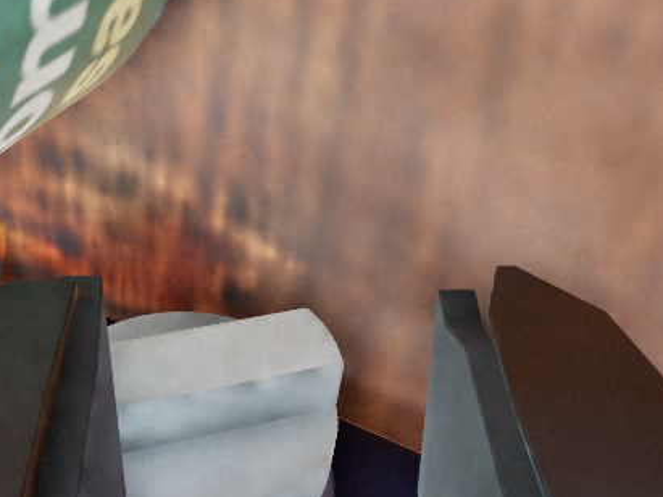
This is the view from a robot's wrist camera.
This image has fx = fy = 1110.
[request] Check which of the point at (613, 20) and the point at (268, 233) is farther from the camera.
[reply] point at (268, 233)
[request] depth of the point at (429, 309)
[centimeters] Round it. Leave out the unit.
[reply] 11
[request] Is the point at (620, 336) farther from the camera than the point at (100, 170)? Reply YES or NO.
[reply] NO
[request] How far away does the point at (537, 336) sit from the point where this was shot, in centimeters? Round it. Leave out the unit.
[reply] 7
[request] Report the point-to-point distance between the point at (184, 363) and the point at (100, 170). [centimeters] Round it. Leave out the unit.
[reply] 3
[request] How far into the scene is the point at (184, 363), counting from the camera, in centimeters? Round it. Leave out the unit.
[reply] 10
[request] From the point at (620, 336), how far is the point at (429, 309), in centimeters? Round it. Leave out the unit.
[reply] 3
